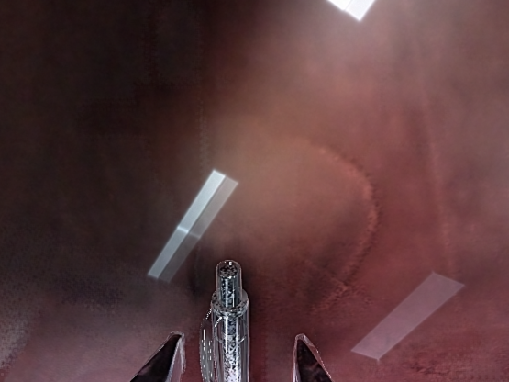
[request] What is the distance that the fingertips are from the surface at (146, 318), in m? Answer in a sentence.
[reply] The distance separating the surface at (146, 318) from the fingertips is 0.031 metres.
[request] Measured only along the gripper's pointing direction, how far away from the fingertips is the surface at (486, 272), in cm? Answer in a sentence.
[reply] The axial distance from the jaws to the surface at (486, 272) is 0.5 centimetres.
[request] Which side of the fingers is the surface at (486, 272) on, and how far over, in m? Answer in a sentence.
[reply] To line the gripper up with the surface at (486, 272), it needs to move 0.065 metres to the right.
